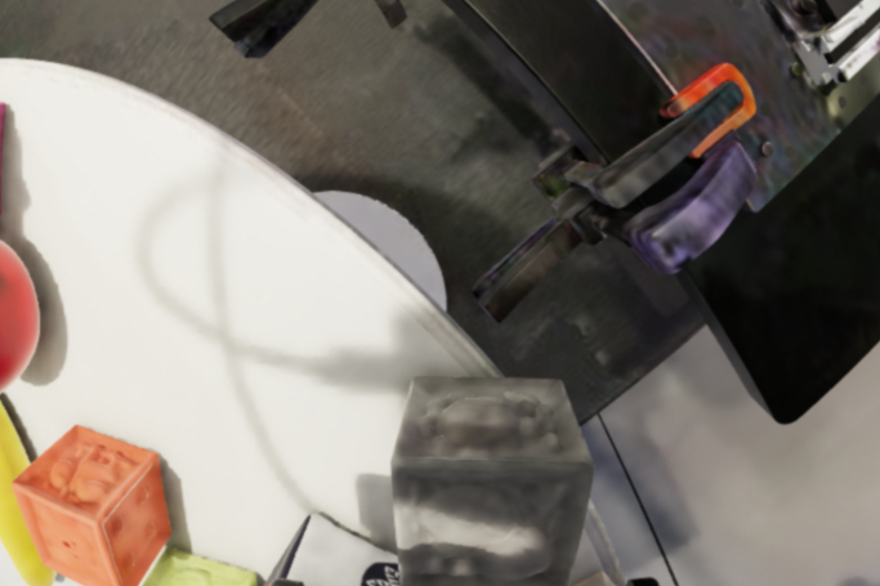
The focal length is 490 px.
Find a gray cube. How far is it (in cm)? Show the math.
Position in the image: (522, 499)
Edges: (391, 485), (592, 485)
Size in the image = 592 - 391 = 201 px
Real size ≈ 5.4 cm
Depth = focal length × real size / size in the image = 490 × 5.4 / 201 = 13.2 cm
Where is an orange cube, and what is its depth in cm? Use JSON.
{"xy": [111, 510], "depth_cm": 14.8}
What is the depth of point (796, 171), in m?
0.199
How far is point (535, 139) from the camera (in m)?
1.128
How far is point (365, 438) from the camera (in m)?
0.182
